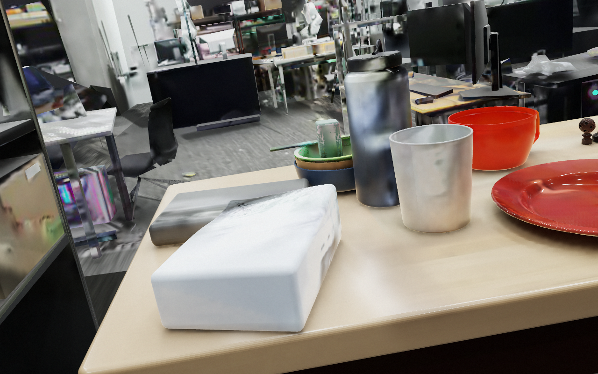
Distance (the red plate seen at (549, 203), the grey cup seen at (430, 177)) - 7 in
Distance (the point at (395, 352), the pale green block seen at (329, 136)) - 16 in
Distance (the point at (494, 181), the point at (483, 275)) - 12 in
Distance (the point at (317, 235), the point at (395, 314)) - 4 in
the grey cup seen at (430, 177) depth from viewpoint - 24 in
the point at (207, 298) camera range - 19 in
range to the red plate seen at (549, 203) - 27 in
